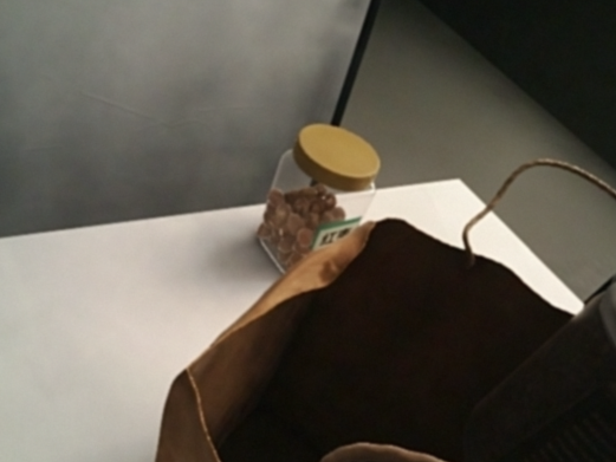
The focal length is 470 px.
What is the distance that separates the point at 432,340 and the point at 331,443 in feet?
0.54

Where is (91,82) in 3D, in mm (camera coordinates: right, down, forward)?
(-306, -211, 710)

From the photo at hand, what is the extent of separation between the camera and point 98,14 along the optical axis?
0.65m

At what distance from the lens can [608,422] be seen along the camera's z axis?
0.15 metres

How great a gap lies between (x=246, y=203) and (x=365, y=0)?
18.81 inches

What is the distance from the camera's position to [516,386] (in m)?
0.20

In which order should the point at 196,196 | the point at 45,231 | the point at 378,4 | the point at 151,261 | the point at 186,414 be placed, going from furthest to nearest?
the point at 196,196 > the point at 45,231 > the point at 378,4 > the point at 151,261 > the point at 186,414

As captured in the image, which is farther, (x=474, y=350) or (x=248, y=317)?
(x=474, y=350)

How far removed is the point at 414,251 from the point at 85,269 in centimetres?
36.5

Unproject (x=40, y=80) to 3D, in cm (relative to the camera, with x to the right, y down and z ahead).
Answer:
(-35.9, -20.2, 67.8)

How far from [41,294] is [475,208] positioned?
664 mm

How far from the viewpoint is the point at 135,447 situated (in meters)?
0.38

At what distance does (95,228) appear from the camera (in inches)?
20.89

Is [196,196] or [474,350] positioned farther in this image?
[196,196]

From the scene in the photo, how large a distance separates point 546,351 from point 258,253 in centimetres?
42.1

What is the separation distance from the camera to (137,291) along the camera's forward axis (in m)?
0.49

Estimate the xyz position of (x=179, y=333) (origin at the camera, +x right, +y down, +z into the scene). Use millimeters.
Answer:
(-123, 102, 464)

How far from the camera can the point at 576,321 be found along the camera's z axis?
0.573ft

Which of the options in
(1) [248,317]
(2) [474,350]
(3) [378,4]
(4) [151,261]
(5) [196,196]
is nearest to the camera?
(1) [248,317]

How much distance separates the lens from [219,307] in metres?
0.50

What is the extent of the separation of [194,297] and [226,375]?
0.910 feet

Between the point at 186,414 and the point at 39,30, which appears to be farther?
the point at 39,30

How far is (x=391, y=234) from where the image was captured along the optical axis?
256 mm
